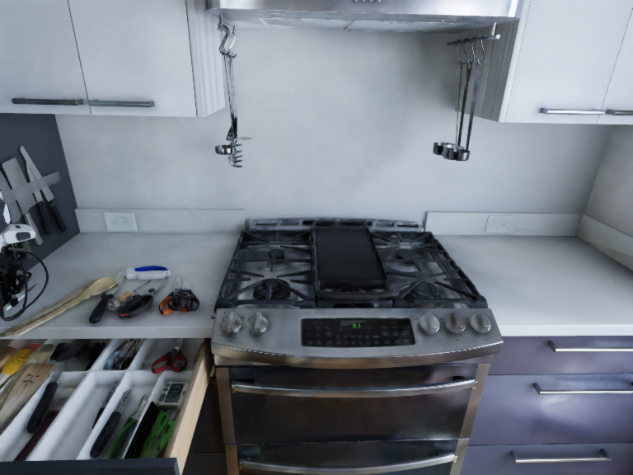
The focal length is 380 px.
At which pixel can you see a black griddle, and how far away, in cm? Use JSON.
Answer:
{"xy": [335, 251], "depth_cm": 130.0}

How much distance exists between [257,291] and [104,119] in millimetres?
886

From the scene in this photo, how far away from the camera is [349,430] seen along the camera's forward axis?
44.96 inches

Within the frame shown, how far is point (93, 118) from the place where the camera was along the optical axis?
140.3 centimetres

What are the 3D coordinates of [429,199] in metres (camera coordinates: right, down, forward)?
(0.469, -0.160, 1.581)

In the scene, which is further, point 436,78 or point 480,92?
point 436,78

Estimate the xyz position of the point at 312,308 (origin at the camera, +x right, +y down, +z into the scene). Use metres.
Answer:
(-0.010, 0.196, 1.057)

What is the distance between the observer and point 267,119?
142.7cm

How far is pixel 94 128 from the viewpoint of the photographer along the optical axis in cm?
141.7

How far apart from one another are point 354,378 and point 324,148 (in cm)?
85.5

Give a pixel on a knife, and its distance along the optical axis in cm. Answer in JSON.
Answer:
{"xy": [49, 231], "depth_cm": 134.3}

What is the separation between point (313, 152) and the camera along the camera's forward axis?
4.872ft

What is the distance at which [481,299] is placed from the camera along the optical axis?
42.66 inches

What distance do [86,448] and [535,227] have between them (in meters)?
1.723

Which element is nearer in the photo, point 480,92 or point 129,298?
point 129,298

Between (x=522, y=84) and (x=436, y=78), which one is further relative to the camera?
(x=436, y=78)

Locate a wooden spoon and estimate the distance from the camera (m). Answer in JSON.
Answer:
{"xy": [110, 283], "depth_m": 1.180}

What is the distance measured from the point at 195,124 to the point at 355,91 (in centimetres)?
60.8

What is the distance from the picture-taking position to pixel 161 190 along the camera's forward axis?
1.523m

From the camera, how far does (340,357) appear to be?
3.119 feet
